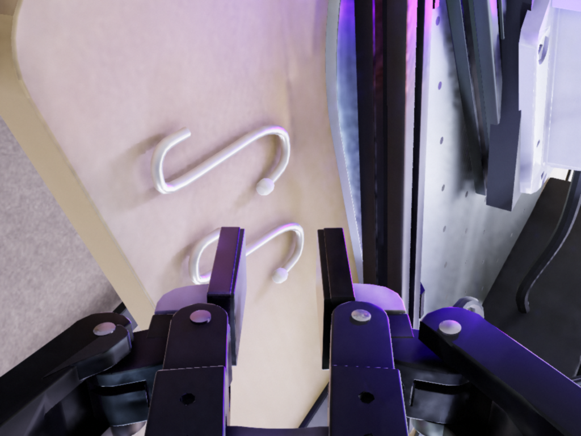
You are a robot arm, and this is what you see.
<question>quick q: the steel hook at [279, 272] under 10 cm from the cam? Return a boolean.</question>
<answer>False</answer>
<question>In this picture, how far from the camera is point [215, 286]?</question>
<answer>13.2 cm</answer>
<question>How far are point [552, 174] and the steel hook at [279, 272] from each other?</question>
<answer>60.0 cm</answer>
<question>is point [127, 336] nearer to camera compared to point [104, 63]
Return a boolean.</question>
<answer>True</answer>
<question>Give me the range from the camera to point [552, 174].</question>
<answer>73.5 cm</answer>
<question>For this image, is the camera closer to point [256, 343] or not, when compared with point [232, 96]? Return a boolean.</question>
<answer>False</answer>
